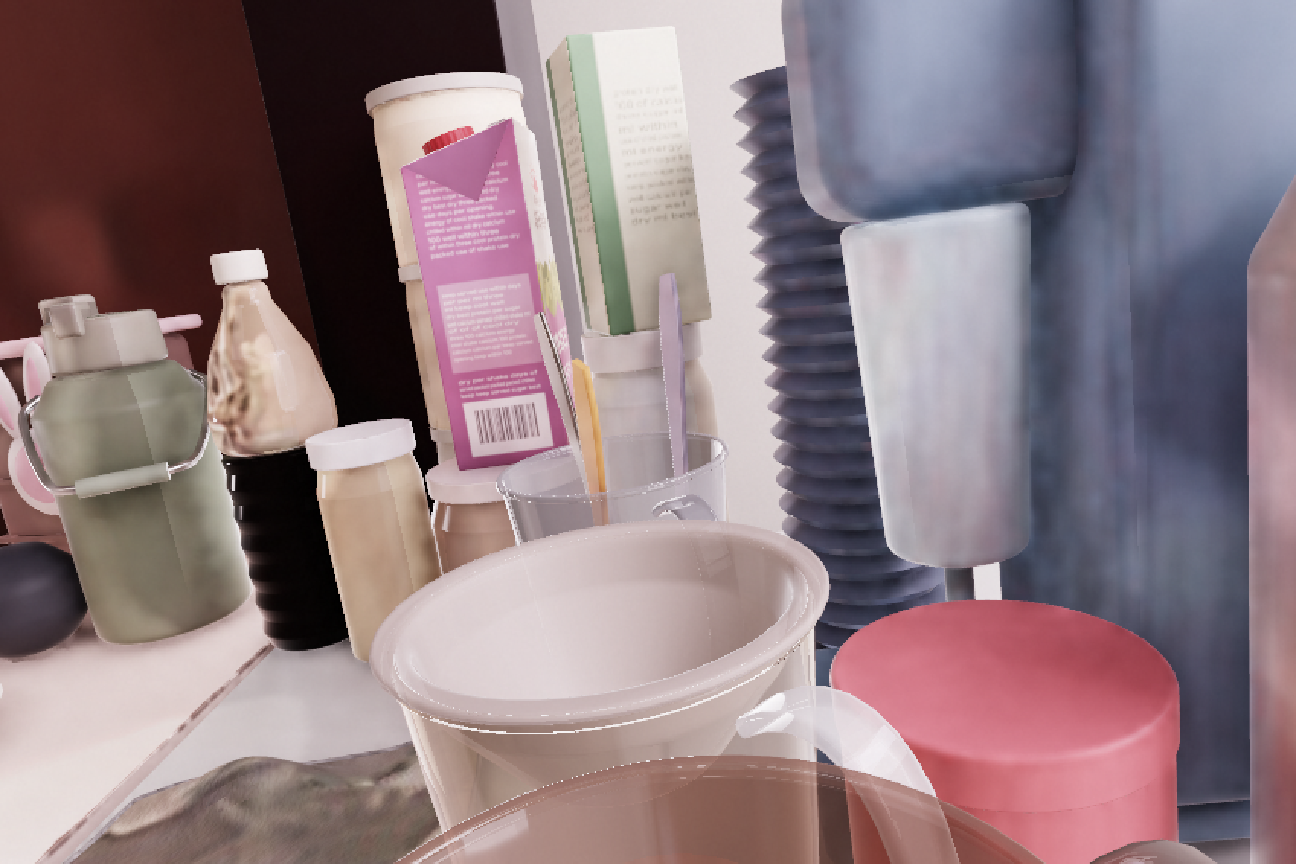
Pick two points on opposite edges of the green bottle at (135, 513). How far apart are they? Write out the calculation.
True span: about 18.9 cm
Edge pixels: (105, 370), (163, 639)
Span in pixels = sqrt((163 - 105)^2 + (639 - 370)^2) = 275 px
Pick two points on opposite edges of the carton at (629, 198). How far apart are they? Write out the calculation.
True span: about 14.9 cm
Edge pixels: (608, 32), (646, 330)
Span in pixels = sqrt((646 - 608)^2 + (330 - 32)^2) = 300 px
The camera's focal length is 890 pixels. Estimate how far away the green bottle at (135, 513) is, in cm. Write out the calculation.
Depth = focal length * true span / span in pixels = 890 * 18.9 / 275 = 61.2 cm
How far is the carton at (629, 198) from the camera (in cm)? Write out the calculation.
Depth = focal length * true span / span in pixels = 890 * 14.9 / 300 = 44.2 cm
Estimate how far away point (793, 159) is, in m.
0.397
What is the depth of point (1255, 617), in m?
0.220
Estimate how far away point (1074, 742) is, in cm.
20.0
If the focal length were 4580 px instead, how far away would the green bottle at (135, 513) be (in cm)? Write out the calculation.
Depth = focal length * true span / span in pixels = 4580 * 18.9 / 275 = 314.8 cm
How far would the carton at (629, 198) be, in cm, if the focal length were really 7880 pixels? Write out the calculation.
Depth = focal length * true span / span in pixels = 7880 * 14.9 / 300 = 391.4 cm
